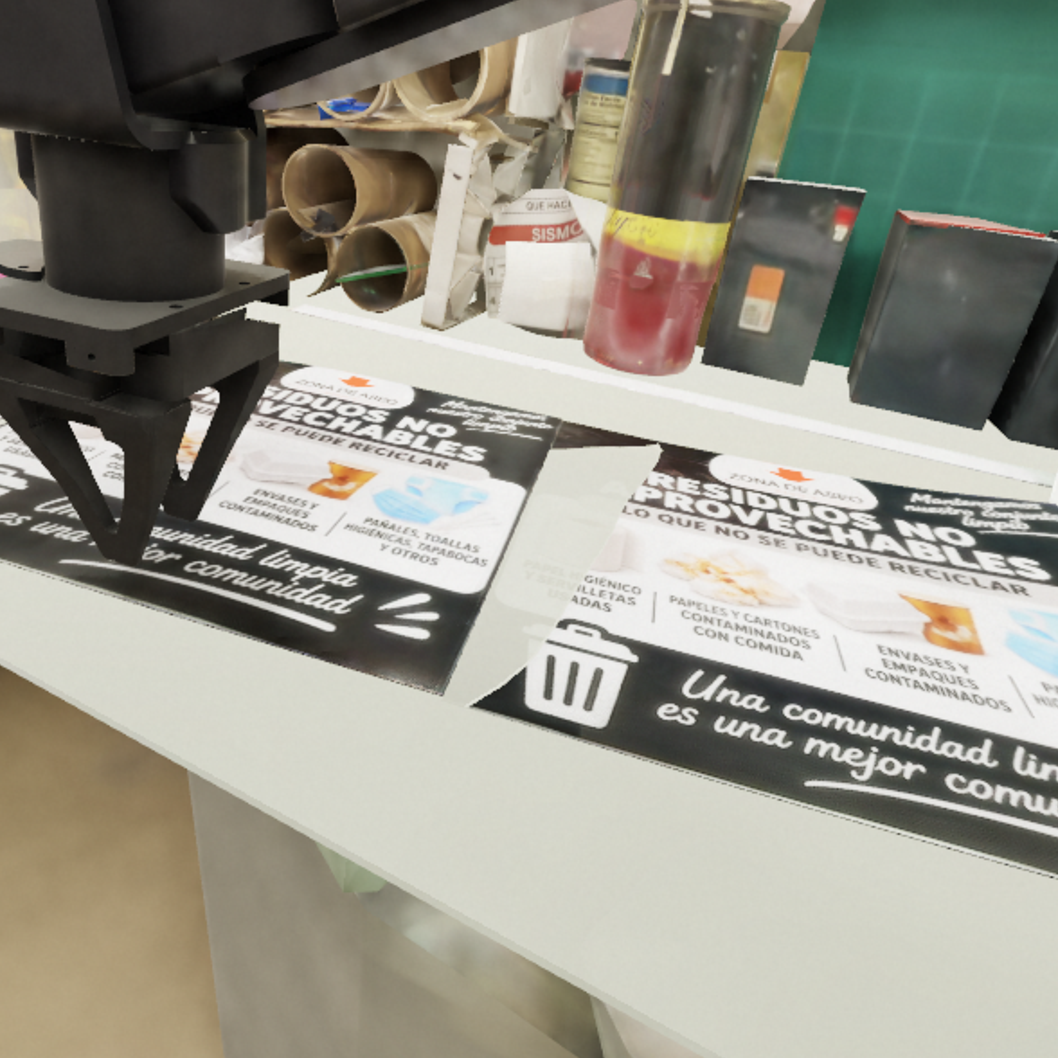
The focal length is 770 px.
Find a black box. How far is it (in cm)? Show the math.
Location: (771, 286)
Edges: (758, 375), (806, 181)
Size in pixels = sqrt((806 - 758)^2 + (375 - 181)^2) = 200 px
Real size ≈ 16.4 cm
Distance = focal length * real size / size in pixels = 770 * 16.4 / 200 = 63.1 cm
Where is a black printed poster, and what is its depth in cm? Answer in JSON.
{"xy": [767, 659], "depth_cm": 32.4}
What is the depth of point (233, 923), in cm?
56.7
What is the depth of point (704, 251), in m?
0.62
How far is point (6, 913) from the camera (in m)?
0.98
